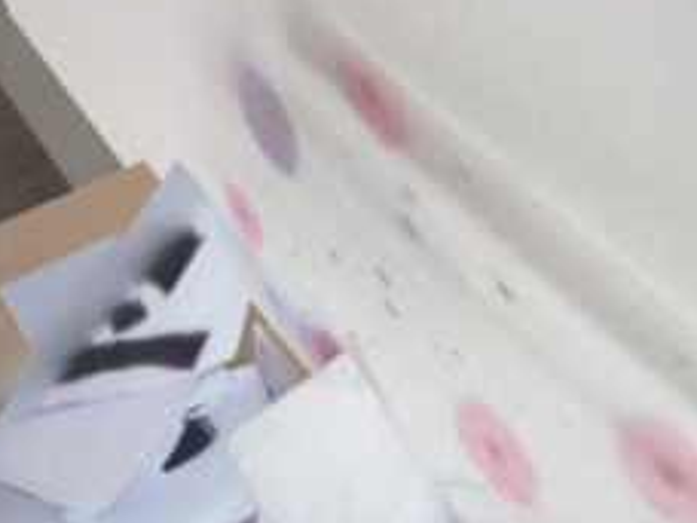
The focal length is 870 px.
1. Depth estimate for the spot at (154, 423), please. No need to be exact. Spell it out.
seventy-nine centimetres
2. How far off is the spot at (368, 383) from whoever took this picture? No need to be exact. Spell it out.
seventy-nine centimetres
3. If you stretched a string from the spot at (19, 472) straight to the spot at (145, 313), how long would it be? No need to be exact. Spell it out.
nineteen centimetres
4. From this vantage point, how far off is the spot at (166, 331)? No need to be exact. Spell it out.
eighty-five centimetres
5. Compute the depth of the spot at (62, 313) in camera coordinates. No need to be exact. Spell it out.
eighty-eight centimetres
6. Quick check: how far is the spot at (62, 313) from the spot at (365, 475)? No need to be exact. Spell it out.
thirty-five centimetres
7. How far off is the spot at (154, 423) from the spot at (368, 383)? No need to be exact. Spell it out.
twenty centimetres
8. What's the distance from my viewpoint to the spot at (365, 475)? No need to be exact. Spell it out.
seventy-six centimetres
